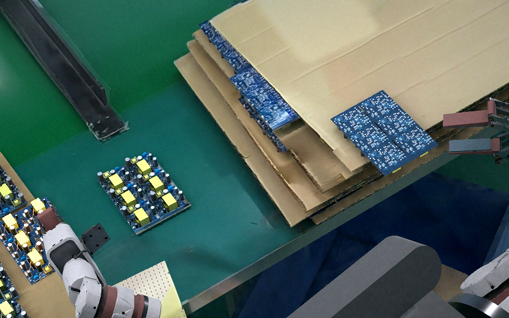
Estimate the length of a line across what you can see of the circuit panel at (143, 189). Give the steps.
Actual size ≈ 9.4 cm
Endpoints: (118, 208), (166, 173)
Apparent size = √((166 - 118)² + (208 - 173)²) = 59 px
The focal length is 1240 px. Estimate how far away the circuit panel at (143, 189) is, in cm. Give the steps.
Distance from the camera = focal length × actual size / apparent size = 1240 × 9.4 / 59 = 197.6 cm
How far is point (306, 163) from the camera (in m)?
1.837
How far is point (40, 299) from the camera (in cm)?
181.5
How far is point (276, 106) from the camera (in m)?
1.890
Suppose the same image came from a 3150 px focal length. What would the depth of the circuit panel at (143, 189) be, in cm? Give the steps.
Distance from the camera = focal length × actual size / apparent size = 3150 × 9.4 / 59 = 501.9 cm
